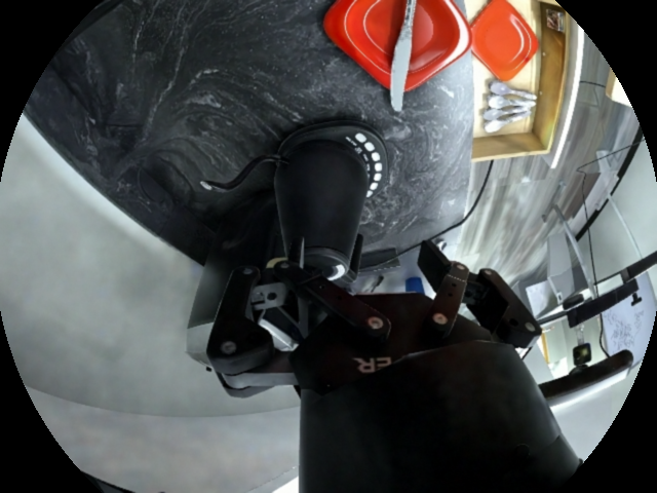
Is the surface at 481,291 set back farther from the camera than the red plate located at 487,48? (Y/N) N.
From the camera's point of view, is the black kettle located at 323,203 or the surface at 501,164 farther away? The surface at 501,164.
Estimate how far from the lens the surface at 419,204 is. 45.5 centimeters.
